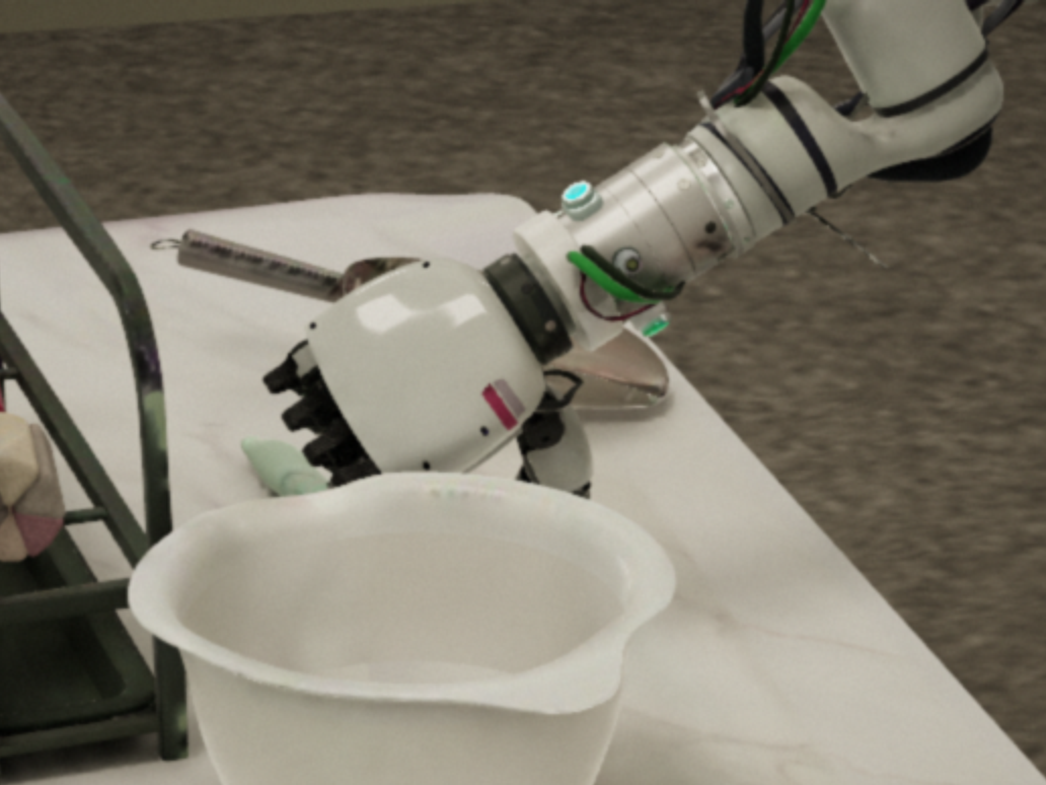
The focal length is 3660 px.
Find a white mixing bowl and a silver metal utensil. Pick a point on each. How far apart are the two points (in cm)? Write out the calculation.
White mixing bowl: pixel (455, 670), depth ≈ 154.4 cm
Silver metal utensil: pixel (242, 256), depth ≈ 196.3 cm
Difference across the image ≈ 24.3 cm
Depth difference = 196.3 − 154.4 = 41.9 cm
Distance = √(difference across the image² + depth difference²) = √(24.3² + 41.9²) = 48.4 cm
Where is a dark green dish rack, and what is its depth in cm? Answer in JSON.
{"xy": [29, 670], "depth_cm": 163.5}
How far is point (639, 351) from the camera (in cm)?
196.9
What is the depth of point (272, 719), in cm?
139.0
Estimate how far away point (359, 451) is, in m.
1.603
